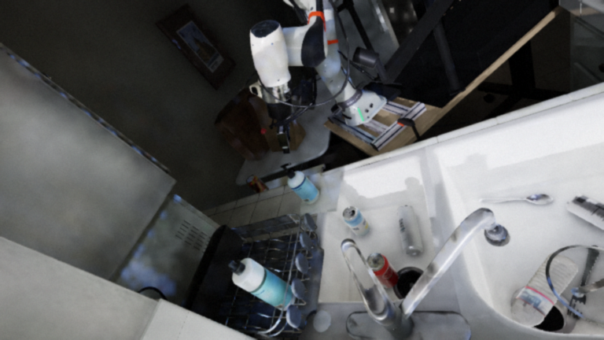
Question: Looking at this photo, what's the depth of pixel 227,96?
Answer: 7.0 ft

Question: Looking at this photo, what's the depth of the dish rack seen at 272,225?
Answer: 2.8 ft

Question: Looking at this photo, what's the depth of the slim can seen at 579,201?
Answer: 2.2 ft

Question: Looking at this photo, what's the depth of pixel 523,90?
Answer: 5.3 ft

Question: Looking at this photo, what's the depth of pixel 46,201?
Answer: 1.9 ft

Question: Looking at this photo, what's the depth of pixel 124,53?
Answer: 5.0 ft

